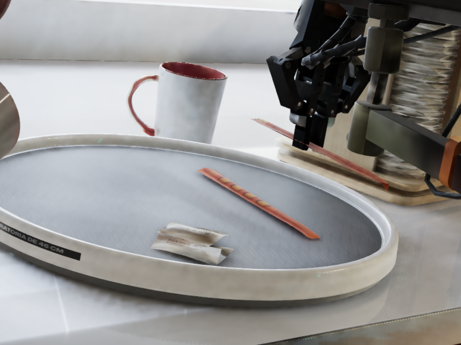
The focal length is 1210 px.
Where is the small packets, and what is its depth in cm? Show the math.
Pixel: (198, 234)
Edge pixels: (163, 228), (219, 239)
Size in pixels = √((219 − 163)² + (239 − 228)²) = 57 px
Physical size ≈ 5.8 cm
Depth = focal length × physical size / size in pixels = 1210 × 5.8 / 57 = 123.1 cm
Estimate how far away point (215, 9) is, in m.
2.194
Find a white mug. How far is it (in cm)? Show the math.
Pixel: (188, 104)
Edge pixels: (126, 93), (219, 106)
Size in pixels = √((219 − 126)² + (106 − 93)²) = 94 px
Physical size ≈ 11.9 cm
Depth = focal length × physical size / size in pixels = 1210 × 11.9 / 94 = 153.2 cm
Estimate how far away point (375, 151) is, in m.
1.007
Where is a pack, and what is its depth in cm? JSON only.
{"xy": [349, 164], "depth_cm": 124.9}
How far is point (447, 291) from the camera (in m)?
1.216
